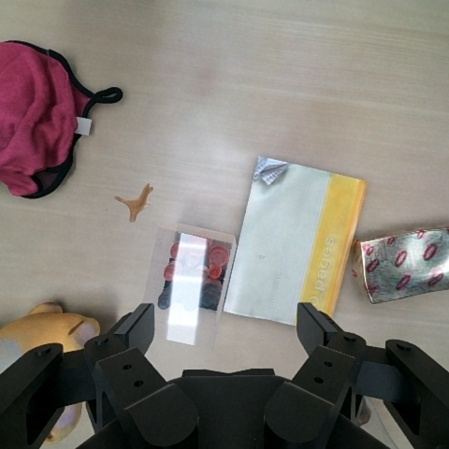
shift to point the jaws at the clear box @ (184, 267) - 4.0 cm to the left; 0.9 cm up
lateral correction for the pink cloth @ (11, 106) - left
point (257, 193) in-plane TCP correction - 4.3 cm to the right; 8.7 cm up
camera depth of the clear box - 23.2 cm
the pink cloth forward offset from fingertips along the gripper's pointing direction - 14.3 cm
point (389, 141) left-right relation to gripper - right
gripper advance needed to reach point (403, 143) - 16.5 cm
